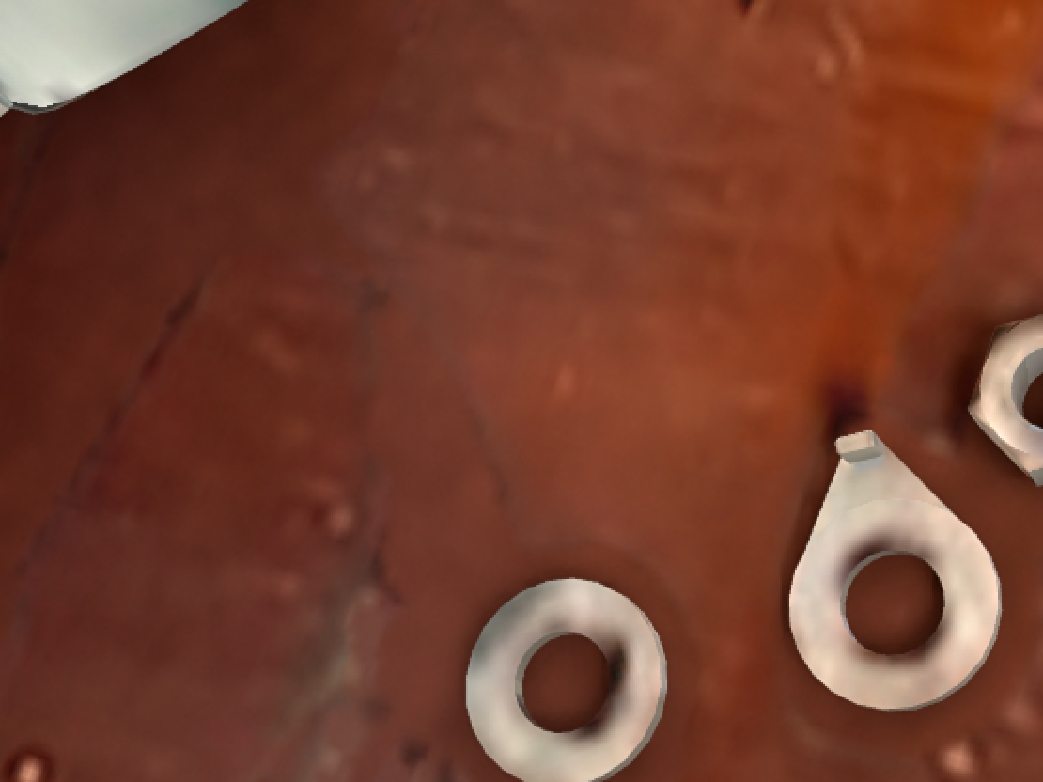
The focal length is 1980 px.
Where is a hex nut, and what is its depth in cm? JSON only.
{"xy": [1004, 361], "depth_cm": 15.2}
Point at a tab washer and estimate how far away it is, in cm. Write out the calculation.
Position in the image: (848, 519)
Opposite edges: (815, 526), (970, 678)
Size in pixels = sqrt((970 - 815)**2 + (678 - 526)**2) = 217 px
Real size ~ 1.8 cm
Distance from the camera = focal length * real size / size in pixels = 1980 * 1.8 / 217 = 16.4 cm
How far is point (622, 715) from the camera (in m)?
0.159
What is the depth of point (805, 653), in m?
0.156
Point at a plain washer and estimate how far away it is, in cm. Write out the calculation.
Position in the image: (551, 758)
Opposite edges: (519, 777), (613, 590)
Size in pixels = sqrt((613 - 519)**2 + (777 - 590)**2) = 209 px
Real size ~ 1.7 cm
Distance from the camera = focal length * real size / size in pixels = 1980 * 1.7 / 209 = 16.1 cm
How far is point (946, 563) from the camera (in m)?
0.154
